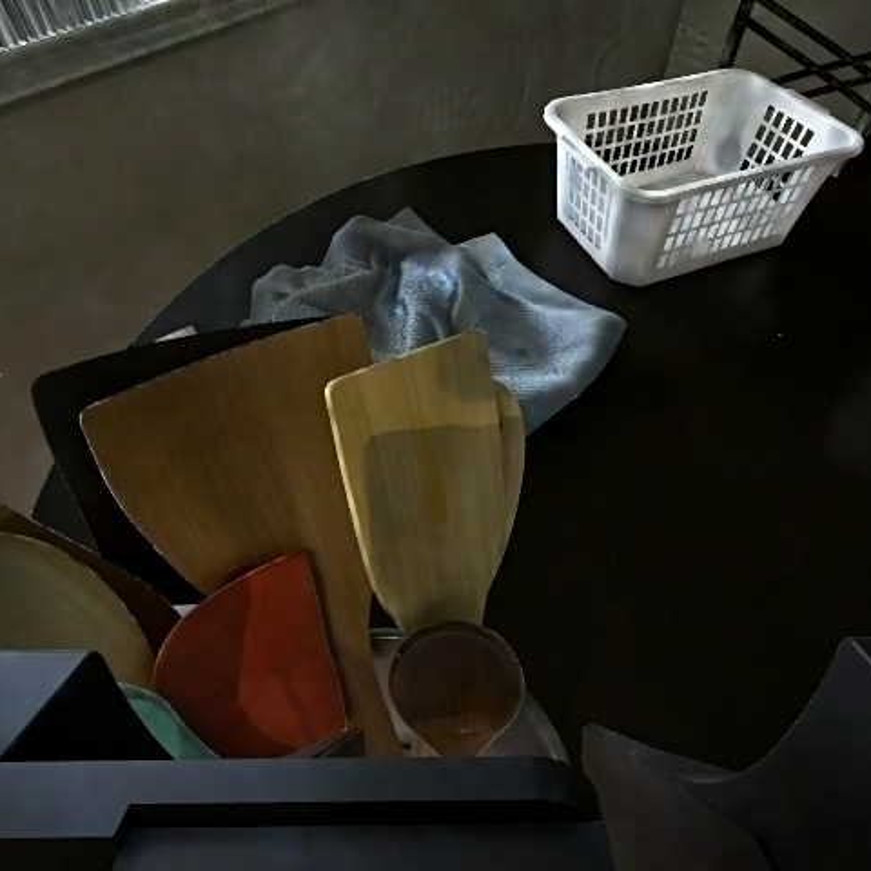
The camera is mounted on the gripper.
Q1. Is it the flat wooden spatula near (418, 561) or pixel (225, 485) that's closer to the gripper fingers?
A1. The flat wooden spatula near (418, 561).

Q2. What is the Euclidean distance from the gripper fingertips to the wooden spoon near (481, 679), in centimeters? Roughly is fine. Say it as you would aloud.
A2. Six centimetres.

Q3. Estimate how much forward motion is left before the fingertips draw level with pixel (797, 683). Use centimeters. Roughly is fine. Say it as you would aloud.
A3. Nineteen centimetres.

